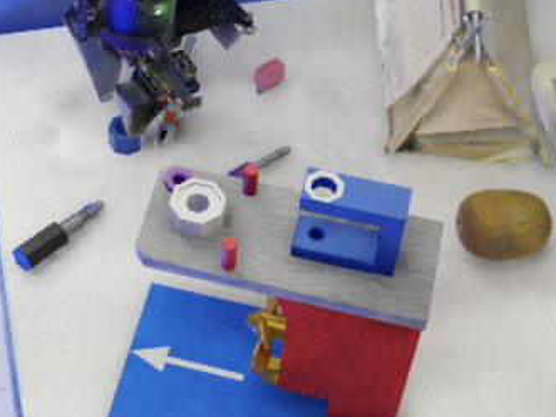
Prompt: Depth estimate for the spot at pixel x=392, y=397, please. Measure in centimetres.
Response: 92.6

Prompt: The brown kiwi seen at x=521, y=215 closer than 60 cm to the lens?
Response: no

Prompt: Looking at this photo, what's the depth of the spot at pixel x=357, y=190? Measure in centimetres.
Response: 79.3

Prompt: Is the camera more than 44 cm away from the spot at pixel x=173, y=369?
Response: yes

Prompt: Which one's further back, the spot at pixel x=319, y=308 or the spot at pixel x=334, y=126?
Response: spot at pixel x=334, y=126

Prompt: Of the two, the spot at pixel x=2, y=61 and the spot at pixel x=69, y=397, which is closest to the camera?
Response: spot at pixel x=69, y=397

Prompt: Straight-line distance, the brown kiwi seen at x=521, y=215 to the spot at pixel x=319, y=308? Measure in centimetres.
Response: 24.6

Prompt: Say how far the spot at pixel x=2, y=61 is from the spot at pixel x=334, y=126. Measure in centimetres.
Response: 29.6

